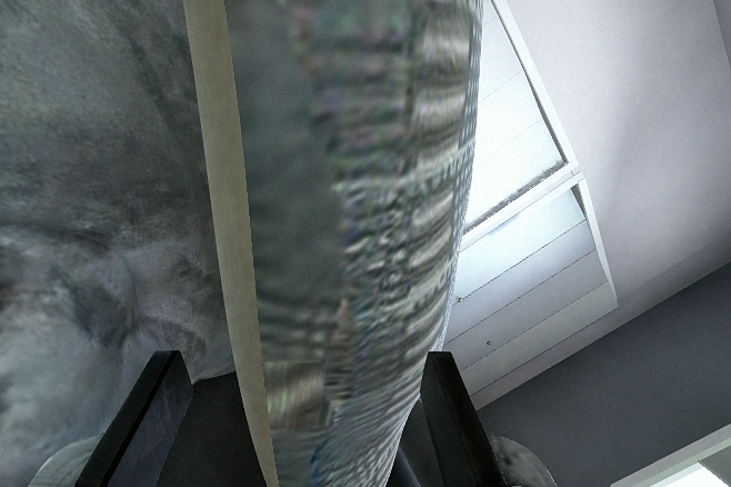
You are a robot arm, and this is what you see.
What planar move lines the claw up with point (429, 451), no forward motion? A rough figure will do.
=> right 11 centimetres; down 24 centimetres
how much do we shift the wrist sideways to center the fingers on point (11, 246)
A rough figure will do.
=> left 9 centimetres
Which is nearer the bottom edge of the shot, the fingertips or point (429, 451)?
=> point (429, 451)
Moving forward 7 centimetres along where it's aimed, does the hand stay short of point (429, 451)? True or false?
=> true
